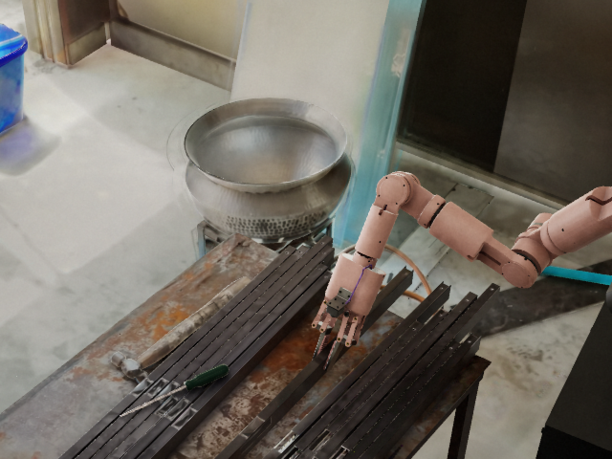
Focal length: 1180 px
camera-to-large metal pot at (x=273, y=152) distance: 3.37 meters
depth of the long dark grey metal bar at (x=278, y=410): 2.00 meters
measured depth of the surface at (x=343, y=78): 3.35 meters
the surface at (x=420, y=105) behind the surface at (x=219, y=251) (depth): 1.32 meters
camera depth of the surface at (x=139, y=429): 1.97 meters
